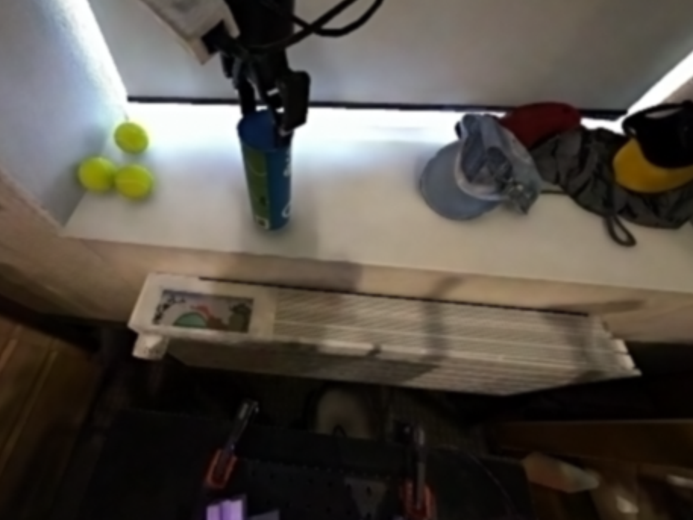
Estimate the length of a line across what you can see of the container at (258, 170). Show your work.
Physical size ≈ 6.8 cm
Endpoints: (247, 186), (290, 185)
Apparent size = sqrt((290 - 247)^2 + (186 - 185)^2) = 43 px
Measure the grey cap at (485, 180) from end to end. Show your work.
Physical size ≈ 22.1 cm
Endpoints: (442, 148), (527, 212)
Apparent size = sqrt((527 - 442)^2 + (212 - 148)^2) = 106 px
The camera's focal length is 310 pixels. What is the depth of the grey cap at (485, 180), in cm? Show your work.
Depth = focal length * physical size / apparent size = 310 * 22.1 / 106 = 64.6 cm
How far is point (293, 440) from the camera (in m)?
0.431
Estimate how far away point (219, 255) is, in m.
0.599
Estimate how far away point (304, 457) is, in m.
0.422
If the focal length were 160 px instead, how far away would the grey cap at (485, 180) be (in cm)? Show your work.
Depth = focal length * physical size / apparent size = 160 * 22.1 / 106 = 33.4 cm
